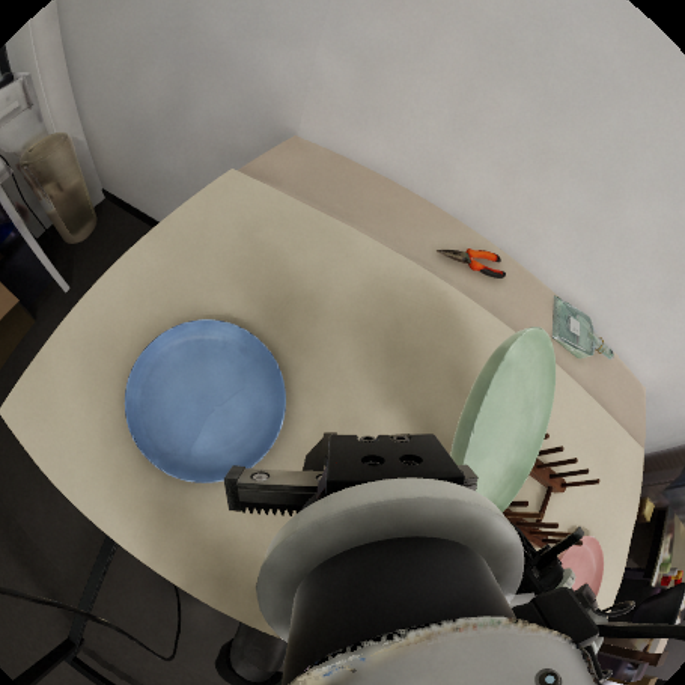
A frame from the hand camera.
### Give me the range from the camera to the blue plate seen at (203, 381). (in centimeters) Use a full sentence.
From the lens, the blue plate seen at (203, 381) is about 35.2 centimeters away.

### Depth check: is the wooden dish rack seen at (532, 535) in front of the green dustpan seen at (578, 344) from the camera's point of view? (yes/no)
Yes

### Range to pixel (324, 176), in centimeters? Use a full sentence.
The range from the camera to pixel (324, 176) is 56.4 centimeters.

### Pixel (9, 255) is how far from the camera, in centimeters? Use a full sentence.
The distance between the lens and pixel (9, 255) is 74.6 centimeters.

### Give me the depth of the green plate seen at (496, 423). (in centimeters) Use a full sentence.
The camera is separated from the green plate seen at (496, 423) by 25.8 centimeters.

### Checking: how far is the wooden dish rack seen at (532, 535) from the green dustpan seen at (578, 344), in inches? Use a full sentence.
Measured point to point, the wooden dish rack seen at (532, 535) and the green dustpan seen at (578, 344) are 15.9 inches apart.

